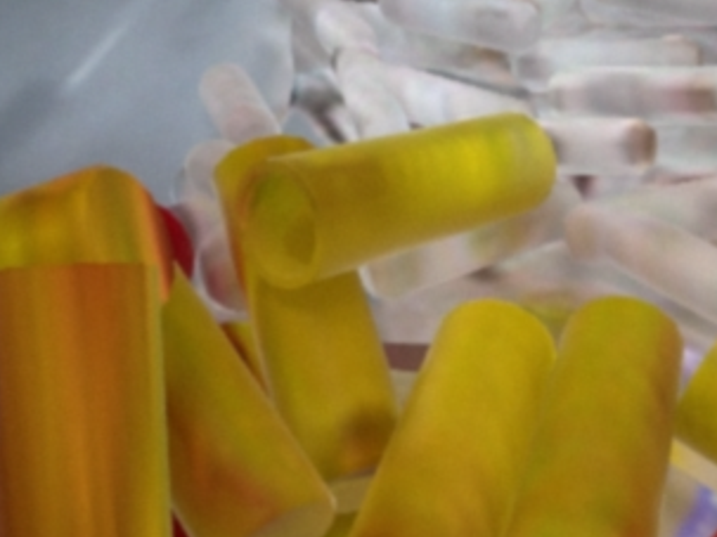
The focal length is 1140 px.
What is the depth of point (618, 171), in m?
0.168
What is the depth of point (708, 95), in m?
0.167
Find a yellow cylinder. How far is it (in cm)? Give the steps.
Location: (614, 422)
Endpoints: (520, 485), (662, 525)
Size in pixels = √((662 − 520)² + (525 − 485)²) = 148 px
Real size ≈ 1.4 cm
Distance from the camera = focal length × real size ÷ size in pixels = 1140 × 1.4 ÷ 148 = 10.8 cm
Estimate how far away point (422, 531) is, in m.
0.102
